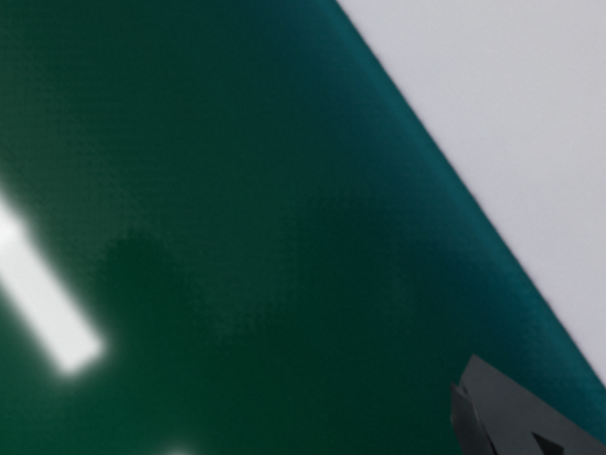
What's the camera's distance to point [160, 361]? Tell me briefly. Approximately 6.9 inches.
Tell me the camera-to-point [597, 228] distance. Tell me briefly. About 6.5 inches from the camera.
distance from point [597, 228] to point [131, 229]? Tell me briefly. I get 2.8 inches.
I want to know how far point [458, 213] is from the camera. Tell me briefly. It's about 6.7 inches away.
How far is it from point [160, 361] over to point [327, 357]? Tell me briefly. ~1.0 inches
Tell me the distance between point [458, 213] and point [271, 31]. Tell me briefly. The distance is about 1.6 inches.
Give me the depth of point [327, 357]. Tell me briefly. I'd estimate 6.8 inches.
